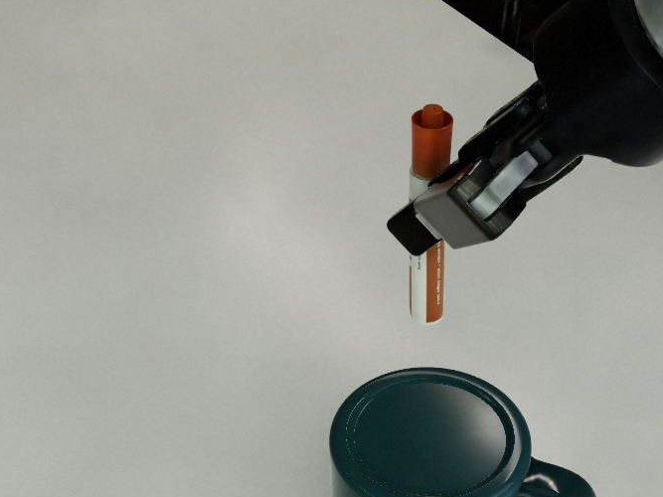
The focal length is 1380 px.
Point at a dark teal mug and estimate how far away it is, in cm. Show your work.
Position in the image: (408, 488)
Opposite edges: (330, 475), (578, 475)
Size in the image = 578 − 330 = 248 px
Physical size ≈ 11.9 cm
Distance from the camera = focal length × physical size / size in the image = 1380 × 11.9 / 248 = 66.2 cm
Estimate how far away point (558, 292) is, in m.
0.902
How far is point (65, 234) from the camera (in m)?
0.977
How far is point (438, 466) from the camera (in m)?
0.662
